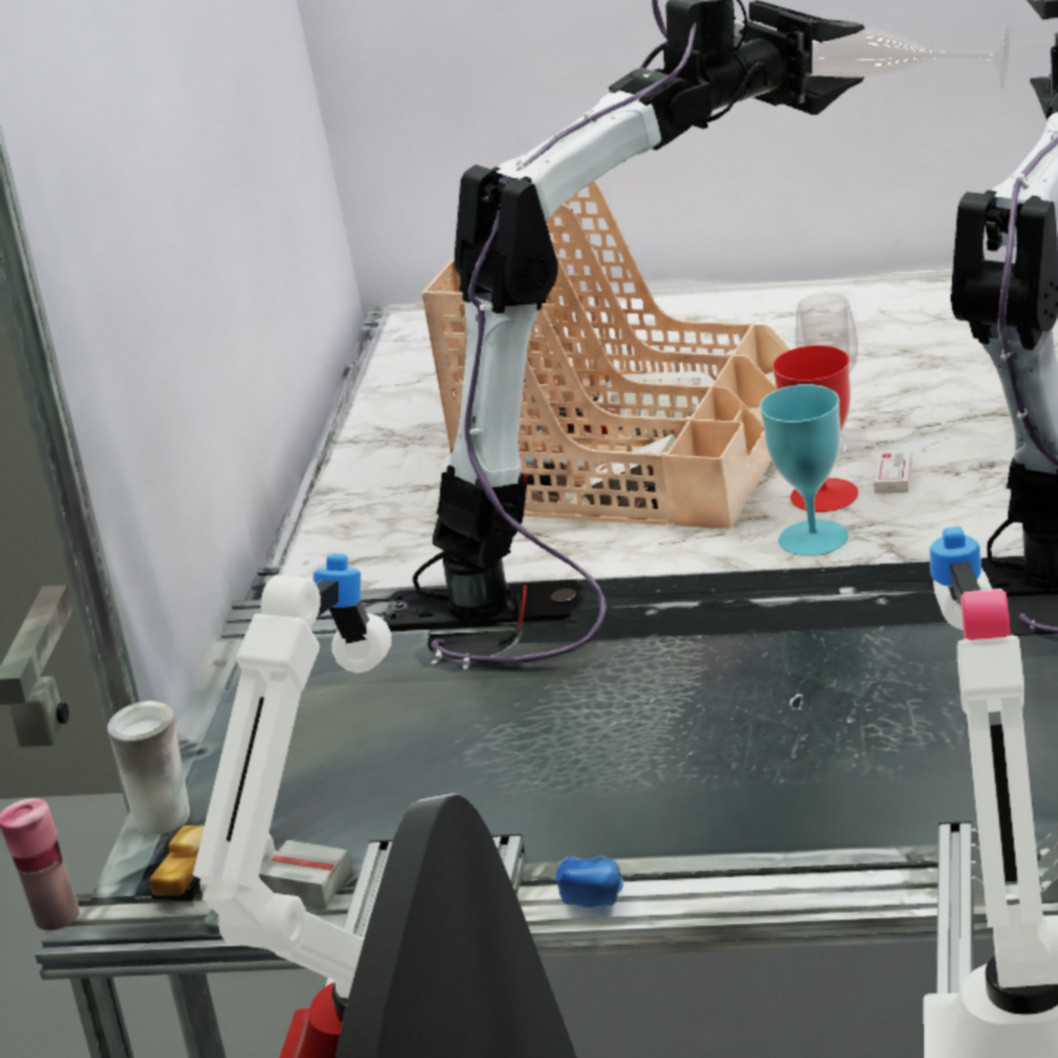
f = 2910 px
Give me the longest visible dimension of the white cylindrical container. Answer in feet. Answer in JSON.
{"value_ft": 0.4}
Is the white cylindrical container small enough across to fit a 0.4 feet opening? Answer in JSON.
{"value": true}
